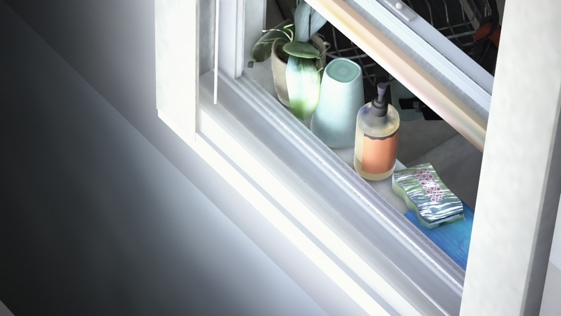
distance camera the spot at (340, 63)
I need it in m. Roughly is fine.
about 3.5 m
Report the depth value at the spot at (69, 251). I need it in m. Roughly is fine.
about 4.4 m
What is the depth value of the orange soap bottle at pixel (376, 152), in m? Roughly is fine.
about 3.5 m
